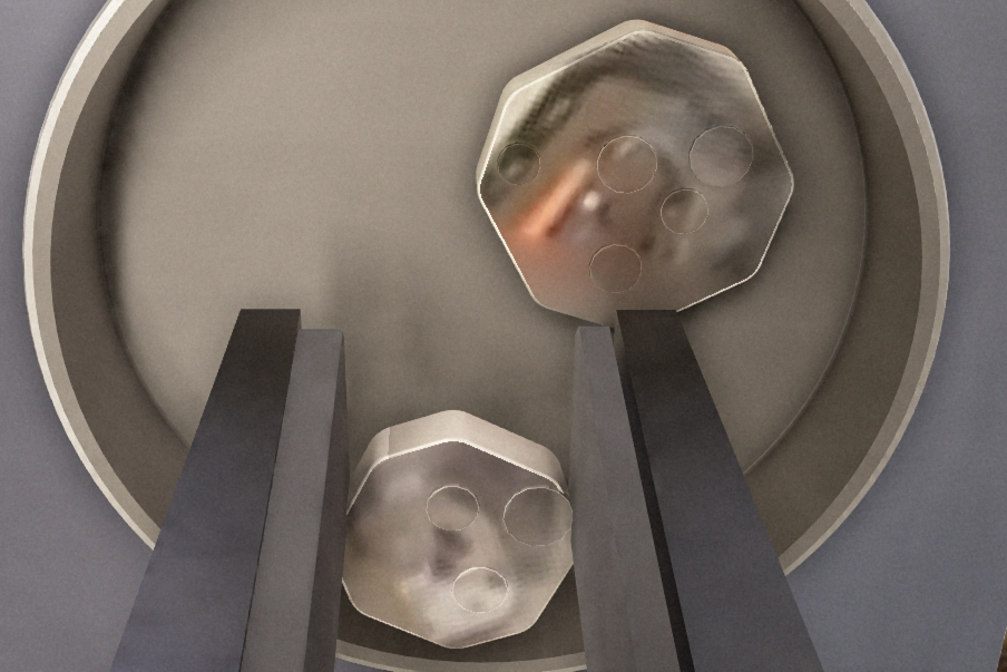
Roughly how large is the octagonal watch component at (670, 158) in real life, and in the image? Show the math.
Physical size: about 2.2 cm
Edges: (502, 242), (765, 111)
Apparent size = sqrt((765 - 502)^2 + (242 - 111)^2) = 294 px
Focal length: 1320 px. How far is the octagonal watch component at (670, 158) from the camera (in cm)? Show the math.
Depth = focal length * physical size / apparent size = 1320 * 2.2 / 294 = 9.9 cm
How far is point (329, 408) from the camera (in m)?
0.081
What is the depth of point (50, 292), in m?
0.097
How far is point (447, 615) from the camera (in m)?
0.095
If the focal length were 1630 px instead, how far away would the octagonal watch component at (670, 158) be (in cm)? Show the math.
Depth = focal length * physical size / apparent size = 1630 * 2.2 / 294 = 12.2 cm
